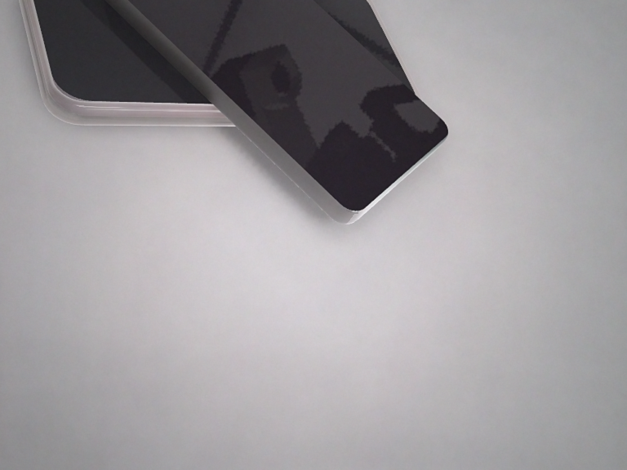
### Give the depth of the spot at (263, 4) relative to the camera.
28.8 centimetres

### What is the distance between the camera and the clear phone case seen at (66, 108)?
23.4 centimetres

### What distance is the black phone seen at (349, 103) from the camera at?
27.7 centimetres

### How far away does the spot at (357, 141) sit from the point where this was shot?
26.7 centimetres

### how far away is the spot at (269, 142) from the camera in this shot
25.0 centimetres

